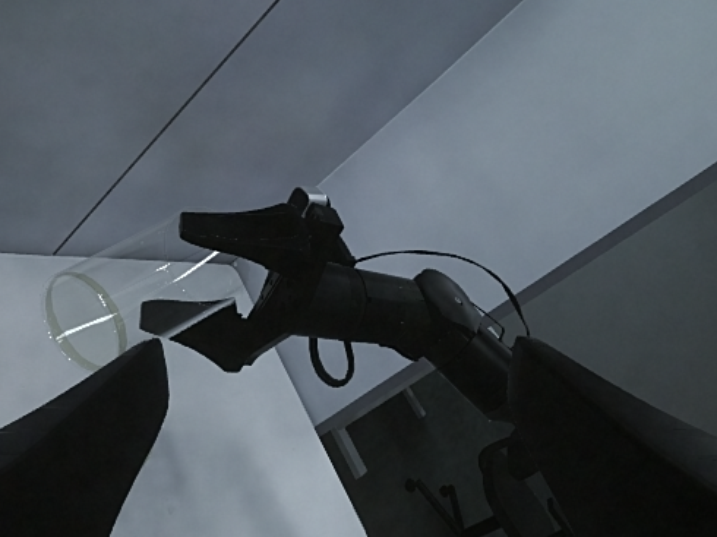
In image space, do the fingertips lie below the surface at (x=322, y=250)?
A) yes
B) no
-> A
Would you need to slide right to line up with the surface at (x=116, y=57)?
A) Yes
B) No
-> B
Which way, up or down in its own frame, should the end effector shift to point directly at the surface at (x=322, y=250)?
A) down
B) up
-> A
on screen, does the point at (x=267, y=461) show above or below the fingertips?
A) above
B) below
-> B
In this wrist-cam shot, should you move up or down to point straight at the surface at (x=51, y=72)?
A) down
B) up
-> B
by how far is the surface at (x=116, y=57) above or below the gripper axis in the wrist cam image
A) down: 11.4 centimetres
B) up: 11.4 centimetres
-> B
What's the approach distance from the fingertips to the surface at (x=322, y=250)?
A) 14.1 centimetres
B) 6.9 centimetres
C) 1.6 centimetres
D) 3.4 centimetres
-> A
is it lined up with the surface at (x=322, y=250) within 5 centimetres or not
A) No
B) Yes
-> B
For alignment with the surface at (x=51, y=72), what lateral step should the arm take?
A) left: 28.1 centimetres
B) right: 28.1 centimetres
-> A
